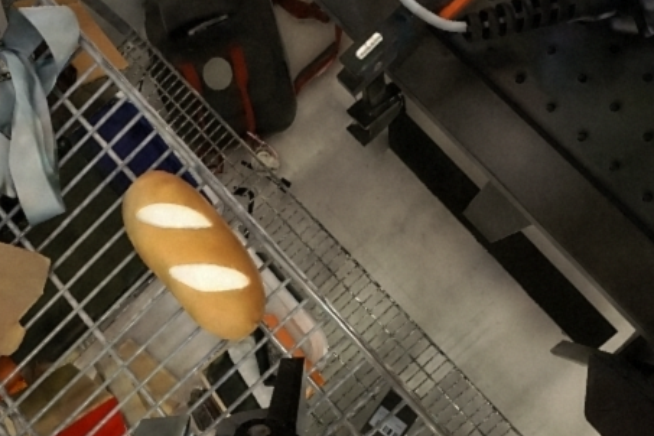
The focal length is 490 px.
true length of the brown bread loaf: 13.3 cm
estimated depth of the brown bread loaf: 32.5 cm
the brown bread loaf real width: 5.9 cm
the rucksack @ (237, 46) camera distance: 104.9 cm
